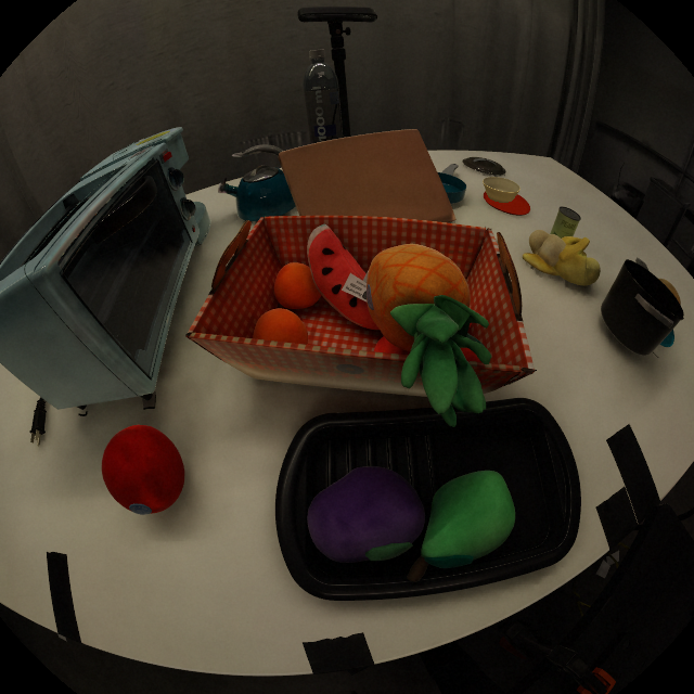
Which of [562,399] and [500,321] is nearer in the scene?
[500,321]

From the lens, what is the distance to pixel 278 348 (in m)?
0.21

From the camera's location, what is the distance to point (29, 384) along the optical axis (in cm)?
21.2

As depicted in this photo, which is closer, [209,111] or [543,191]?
[543,191]

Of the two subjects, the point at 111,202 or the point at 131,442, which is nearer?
the point at 131,442

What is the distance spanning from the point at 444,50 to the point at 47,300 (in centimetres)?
149.9

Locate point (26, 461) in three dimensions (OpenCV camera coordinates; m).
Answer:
(-0.475, 0.170, 0.242)

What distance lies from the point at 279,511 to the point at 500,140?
1.81 m

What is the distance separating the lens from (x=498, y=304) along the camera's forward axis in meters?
0.24

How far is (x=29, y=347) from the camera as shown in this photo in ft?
0.57

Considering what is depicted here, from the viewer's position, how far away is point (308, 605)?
0.588 feet

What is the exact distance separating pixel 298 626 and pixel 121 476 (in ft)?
0.60

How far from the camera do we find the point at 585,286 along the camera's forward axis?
36.5cm

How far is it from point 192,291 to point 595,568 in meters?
1.46

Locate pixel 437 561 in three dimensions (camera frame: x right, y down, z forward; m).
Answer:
(0.060, 0.143, 0.160)

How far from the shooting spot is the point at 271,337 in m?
0.27

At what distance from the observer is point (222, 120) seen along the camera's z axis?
2.643 ft
